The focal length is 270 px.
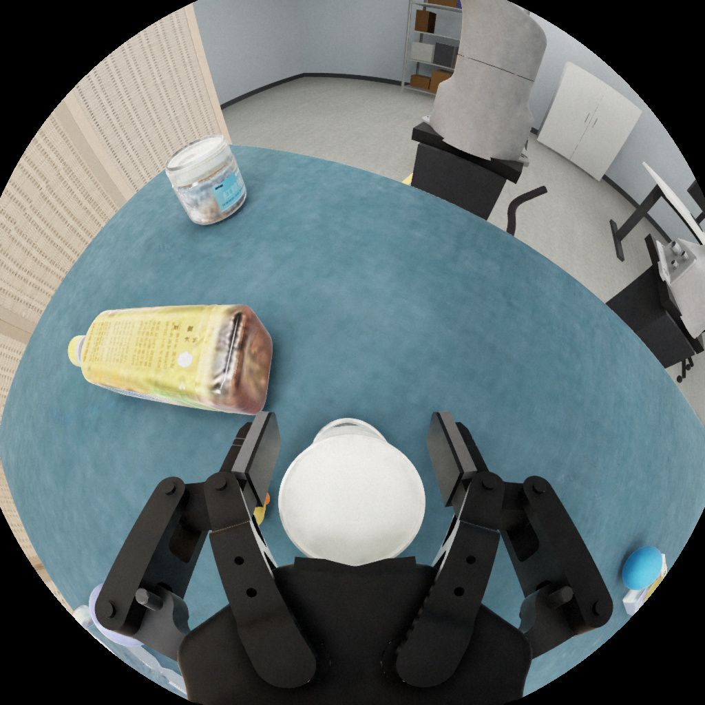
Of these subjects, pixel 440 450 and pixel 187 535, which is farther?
pixel 440 450

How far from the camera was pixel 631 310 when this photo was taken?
0.312 meters

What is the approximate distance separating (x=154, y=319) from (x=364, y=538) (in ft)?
0.534

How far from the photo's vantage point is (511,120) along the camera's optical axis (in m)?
0.210

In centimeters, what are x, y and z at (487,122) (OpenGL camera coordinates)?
(17.7, 30.3, -22.2)

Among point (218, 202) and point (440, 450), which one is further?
point (218, 202)

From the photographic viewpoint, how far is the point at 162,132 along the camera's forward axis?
49.7cm

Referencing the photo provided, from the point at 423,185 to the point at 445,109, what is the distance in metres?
0.138

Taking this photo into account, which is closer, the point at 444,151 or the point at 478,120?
the point at 478,120

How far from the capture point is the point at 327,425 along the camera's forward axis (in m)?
0.167

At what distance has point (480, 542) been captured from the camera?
49 mm

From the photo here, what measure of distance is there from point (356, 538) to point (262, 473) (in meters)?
0.043

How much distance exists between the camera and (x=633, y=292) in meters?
0.316

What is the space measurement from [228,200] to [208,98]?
92.7 centimetres

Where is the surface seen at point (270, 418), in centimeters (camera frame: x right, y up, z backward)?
(-3.4, -2.8, -10.5)

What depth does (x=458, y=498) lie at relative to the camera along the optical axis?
0.259 ft

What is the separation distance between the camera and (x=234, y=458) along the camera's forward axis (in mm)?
87

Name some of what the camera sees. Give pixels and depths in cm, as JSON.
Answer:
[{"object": "yellow drink bottle", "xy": [169, 345], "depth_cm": 12.5}]
